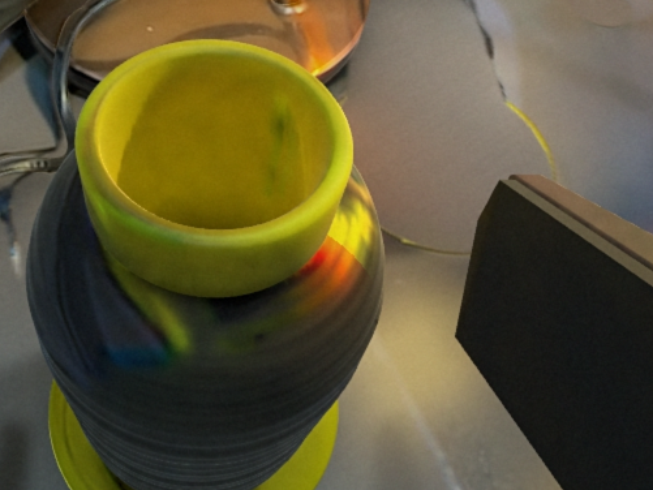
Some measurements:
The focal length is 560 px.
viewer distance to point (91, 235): 6.1 centimetres
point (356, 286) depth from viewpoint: 6.9 centimetres
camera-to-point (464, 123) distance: 21.2 centimetres
